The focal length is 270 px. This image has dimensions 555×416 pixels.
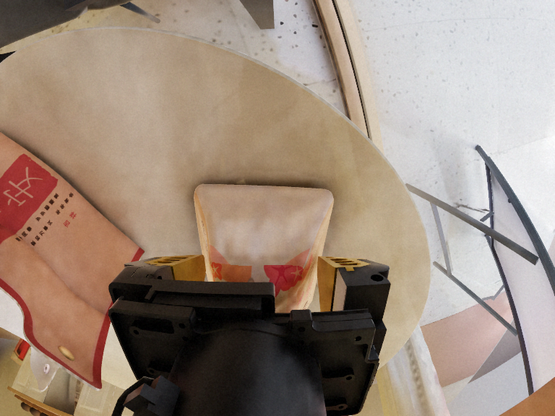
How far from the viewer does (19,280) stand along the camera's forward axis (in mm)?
100

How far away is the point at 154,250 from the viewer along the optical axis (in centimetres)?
21.5

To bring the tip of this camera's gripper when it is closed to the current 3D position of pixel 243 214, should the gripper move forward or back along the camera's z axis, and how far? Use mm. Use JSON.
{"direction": "back", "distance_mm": 22}

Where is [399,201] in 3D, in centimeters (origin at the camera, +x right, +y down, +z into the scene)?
(9.1, -0.5, 18.9)

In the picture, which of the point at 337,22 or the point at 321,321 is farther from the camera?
the point at 337,22

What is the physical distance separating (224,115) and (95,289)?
155mm

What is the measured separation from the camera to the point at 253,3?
29.4 centimetres

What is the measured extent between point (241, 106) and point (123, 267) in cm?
15.5

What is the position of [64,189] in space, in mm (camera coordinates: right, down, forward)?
(-169, -15, 170)

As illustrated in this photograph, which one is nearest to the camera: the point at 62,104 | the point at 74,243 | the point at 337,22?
the point at 62,104

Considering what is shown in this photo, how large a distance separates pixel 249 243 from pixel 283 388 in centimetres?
9.4

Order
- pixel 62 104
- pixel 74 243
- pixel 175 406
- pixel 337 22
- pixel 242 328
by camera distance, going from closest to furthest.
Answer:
pixel 175 406
pixel 242 328
pixel 62 104
pixel 74 243
pixel 337 22

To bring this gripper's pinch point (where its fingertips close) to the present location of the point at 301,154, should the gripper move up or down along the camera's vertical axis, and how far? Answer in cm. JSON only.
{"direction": "up", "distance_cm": 7.5}

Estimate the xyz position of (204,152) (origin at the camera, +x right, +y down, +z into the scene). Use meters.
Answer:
(-0.047, -0.035, 0.168)

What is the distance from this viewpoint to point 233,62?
0.137 metres

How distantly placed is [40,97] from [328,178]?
22.4cm

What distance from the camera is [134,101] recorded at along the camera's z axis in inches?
5.77

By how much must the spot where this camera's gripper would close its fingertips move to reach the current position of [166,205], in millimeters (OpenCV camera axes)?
(-70, -42, 5)

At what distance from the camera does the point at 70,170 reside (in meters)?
0.170

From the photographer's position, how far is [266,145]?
6.53 inches

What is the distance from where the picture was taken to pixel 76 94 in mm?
139

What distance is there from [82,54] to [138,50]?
44 mm

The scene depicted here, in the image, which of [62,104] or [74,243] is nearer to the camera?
[62,104]

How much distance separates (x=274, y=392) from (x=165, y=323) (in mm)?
48

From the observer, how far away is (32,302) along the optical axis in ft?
0.333

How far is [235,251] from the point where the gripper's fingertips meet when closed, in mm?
44

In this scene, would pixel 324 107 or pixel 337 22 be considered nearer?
pixel 324 107
